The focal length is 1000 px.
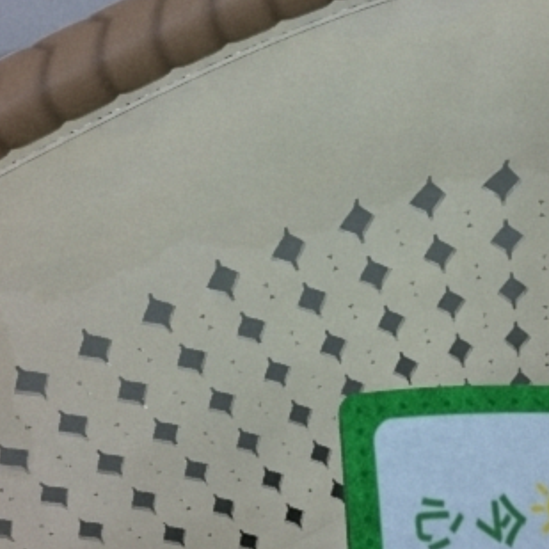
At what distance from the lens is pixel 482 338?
0.673 ft

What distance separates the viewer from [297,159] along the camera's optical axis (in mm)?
156

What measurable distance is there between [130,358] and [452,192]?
0.06m

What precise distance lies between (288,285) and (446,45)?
0.05 m

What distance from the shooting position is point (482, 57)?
0.480 ft

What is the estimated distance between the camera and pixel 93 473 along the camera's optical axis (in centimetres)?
19.5

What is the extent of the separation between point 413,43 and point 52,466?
103 millimetres

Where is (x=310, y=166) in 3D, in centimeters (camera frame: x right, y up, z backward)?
(0.6, 1.7, -15.8)

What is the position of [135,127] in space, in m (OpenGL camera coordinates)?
(-0.019, 0.021, -0.142)

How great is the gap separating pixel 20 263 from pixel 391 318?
0.491 ft

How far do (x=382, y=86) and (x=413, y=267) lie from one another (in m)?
0.05

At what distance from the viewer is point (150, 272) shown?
164 millimetres

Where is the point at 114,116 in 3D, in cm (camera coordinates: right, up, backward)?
(-2.2, 2.2, -13.9)

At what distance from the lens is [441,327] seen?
7.91 inches

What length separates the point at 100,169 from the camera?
145 millimetres

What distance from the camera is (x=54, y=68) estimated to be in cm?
13.2

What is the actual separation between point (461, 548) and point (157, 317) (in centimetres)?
20.3

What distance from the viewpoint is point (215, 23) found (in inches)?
5.26
